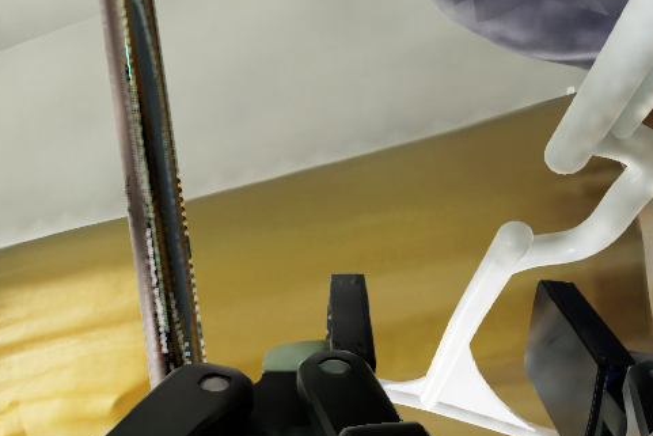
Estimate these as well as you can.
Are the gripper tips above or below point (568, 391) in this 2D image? The gripper tips appear above point (568, 391) in the 2D image.
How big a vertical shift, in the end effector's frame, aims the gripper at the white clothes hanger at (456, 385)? Moving 43 millimetres down aligns it.
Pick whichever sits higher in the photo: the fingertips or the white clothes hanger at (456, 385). The fingertips are higher in the photo.
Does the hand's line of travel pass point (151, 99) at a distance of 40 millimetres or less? nope
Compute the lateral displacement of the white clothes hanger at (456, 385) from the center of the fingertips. Estimate: 14 millimetres to the right.
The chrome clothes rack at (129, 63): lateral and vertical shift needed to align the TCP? Jog 91 millimetres to the left and 33 millimetres up.
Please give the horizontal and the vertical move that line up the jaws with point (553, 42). Just 51 millimetres to the right and 42 millimetres up.
